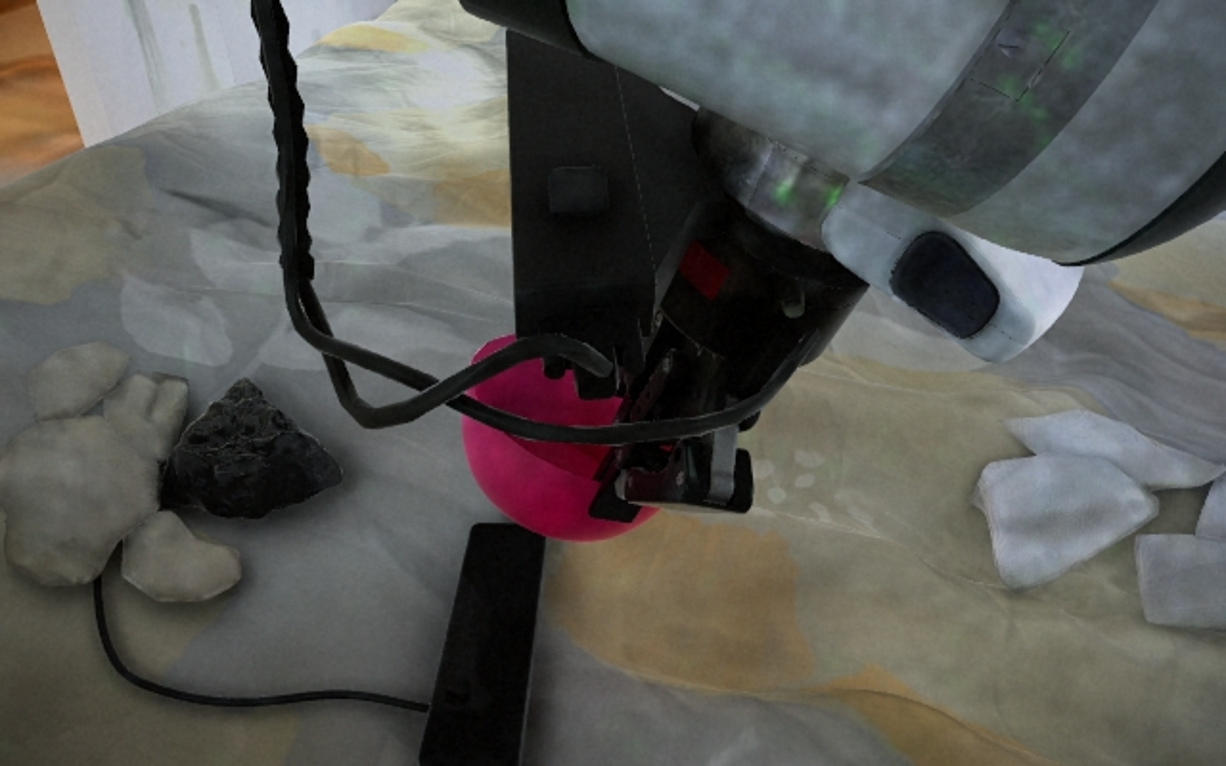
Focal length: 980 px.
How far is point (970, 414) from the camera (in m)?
0.657
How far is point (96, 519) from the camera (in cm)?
54.8
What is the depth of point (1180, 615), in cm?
53.2
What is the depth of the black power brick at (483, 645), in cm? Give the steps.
Real span ≈ 4.5 cm
Opposite edges: (444, 641), (533, 652)
Span in the image = √((533 − 444)² + (652 − 641)²) = 90 px
Depth = focal length × real span ÷ span in the image = 980 × 4.5 ÷ 90 = 49.0 cm
